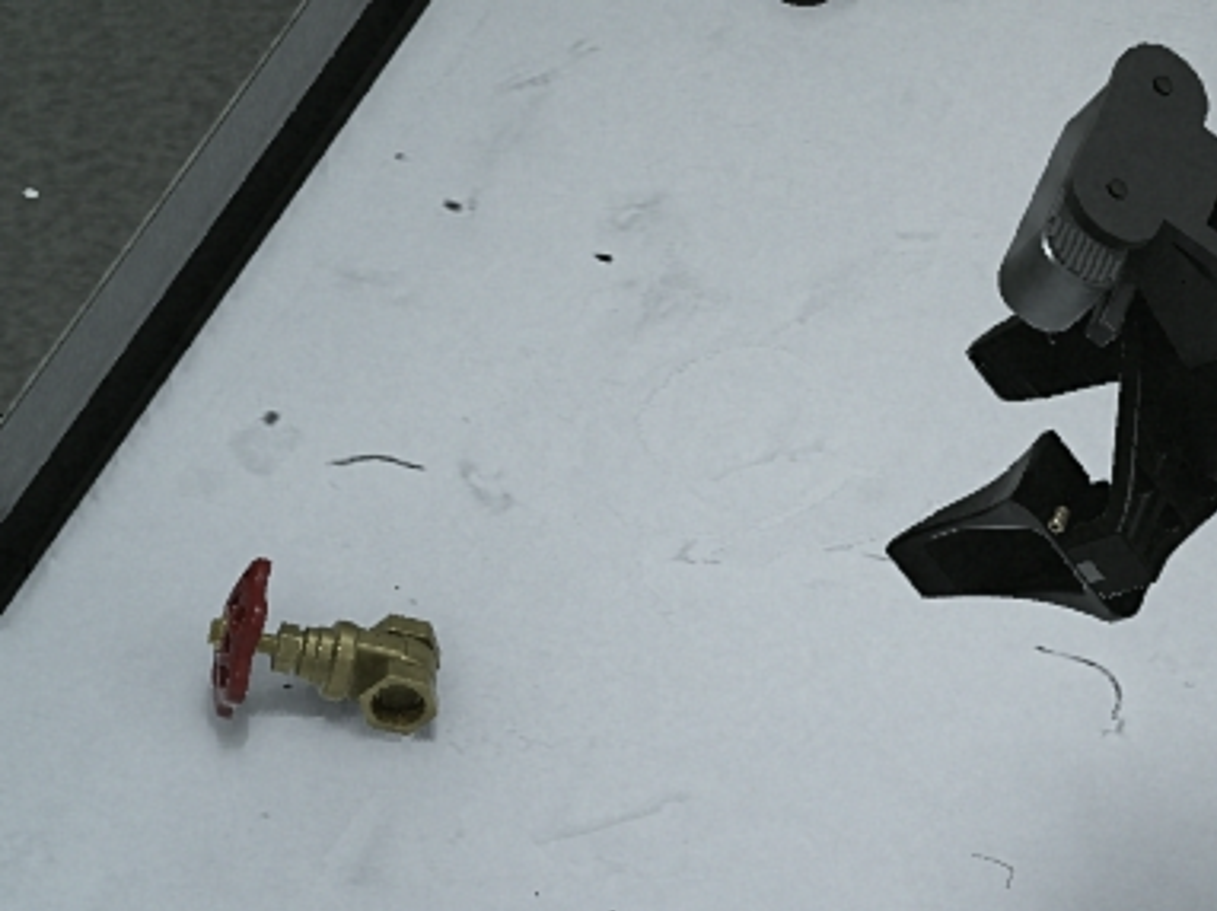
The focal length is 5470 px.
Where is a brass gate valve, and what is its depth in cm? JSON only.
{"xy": [399, 676], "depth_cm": 173.5}
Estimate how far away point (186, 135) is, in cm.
182.5
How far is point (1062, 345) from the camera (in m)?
1.592
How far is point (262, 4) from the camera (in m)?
1.888
